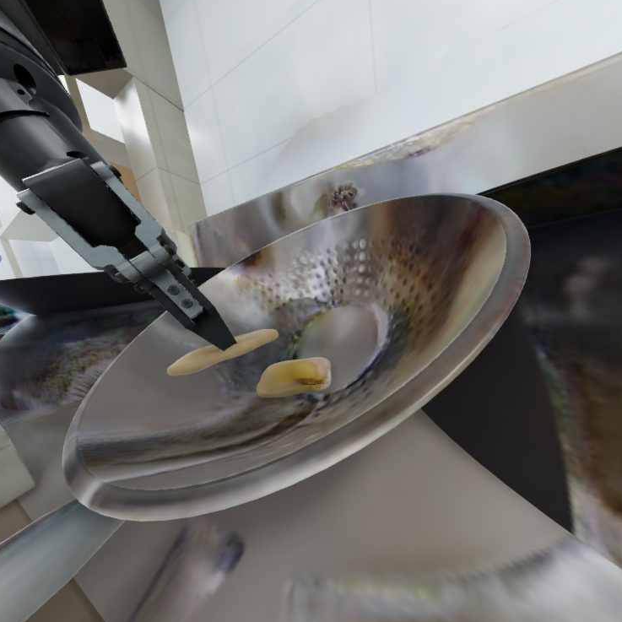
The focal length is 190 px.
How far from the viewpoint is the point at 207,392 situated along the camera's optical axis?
173 millimetres

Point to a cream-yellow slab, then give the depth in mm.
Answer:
(279, 386), 182 mm

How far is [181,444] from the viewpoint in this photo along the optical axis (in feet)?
0.34

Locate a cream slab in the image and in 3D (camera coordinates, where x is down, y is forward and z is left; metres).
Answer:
(257, 339), at (0.020, 0.136, 0.038)

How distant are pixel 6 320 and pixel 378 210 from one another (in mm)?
796

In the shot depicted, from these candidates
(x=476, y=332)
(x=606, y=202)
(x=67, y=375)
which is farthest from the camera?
(x=67, y=375)

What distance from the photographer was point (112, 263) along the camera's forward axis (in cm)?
9.2

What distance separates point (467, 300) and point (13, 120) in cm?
23.4

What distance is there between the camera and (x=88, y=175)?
0.09 m

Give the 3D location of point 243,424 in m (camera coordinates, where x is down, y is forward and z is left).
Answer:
(0.084, 0.140, 0.050)

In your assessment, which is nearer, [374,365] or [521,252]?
[521,252]

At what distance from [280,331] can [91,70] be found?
269mm

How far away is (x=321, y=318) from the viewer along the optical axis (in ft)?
0.87

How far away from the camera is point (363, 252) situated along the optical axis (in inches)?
9.39

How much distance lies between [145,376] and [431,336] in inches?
8.33

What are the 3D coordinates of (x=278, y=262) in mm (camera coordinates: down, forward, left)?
(-74, 293, 51)

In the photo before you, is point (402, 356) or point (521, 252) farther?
point (402, 356)

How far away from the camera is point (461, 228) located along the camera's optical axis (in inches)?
4.90

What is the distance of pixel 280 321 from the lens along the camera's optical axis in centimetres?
27.7
